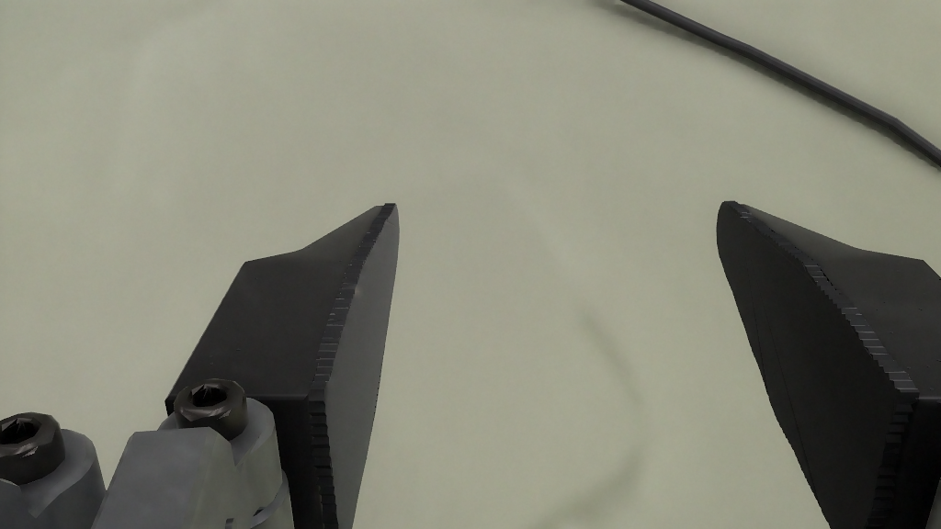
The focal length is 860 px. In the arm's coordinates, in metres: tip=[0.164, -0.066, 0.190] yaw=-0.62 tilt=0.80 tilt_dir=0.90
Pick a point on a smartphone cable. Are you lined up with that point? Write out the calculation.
Smartphone cable: pixel (859, 106)
Where the gripper would land if lowered vertically: (503, 387)
Offset right in the image ≈ 0.117 m
Offset up in the image ≈ 0.094 m
Image right, in the arm's axes = (cos(yaw), sin(yaw)) = (cos(-0.62), sin(-0.62)) = (0.814, -0.581)
Image up, in the arm's axes = (-sin(yaw), cos(yaw)) = (0.581, 0.814)
Move = offset right * image right + offset up * image up = 0.117 * (0.814, -0.581) + 0.094 * (0.581, 0.814) = (0.150, 0.009) m
Target = tip + move = (0.164, -0.066) + (0.150, 0.009) = (0.314, -0.057) m
Distance to move = sqrt(0.150^2 + 0.009^2) = 0.150 m
Lined up (within 0.02 m)? 0.150 >= 0.02, so no
